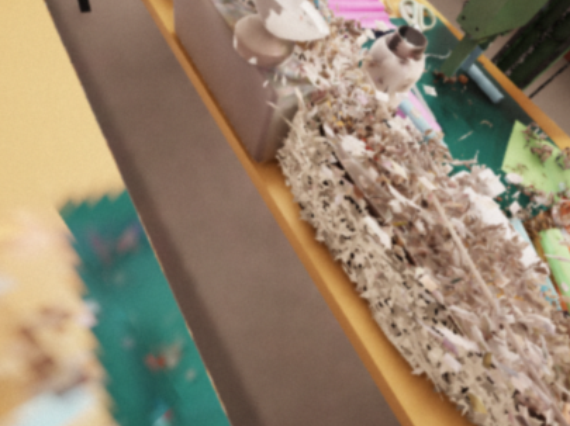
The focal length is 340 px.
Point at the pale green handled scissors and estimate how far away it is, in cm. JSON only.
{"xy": [418, 16], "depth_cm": 71.1}
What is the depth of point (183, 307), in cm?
97.6
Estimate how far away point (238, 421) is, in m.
0.874
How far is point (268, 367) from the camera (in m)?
0.957
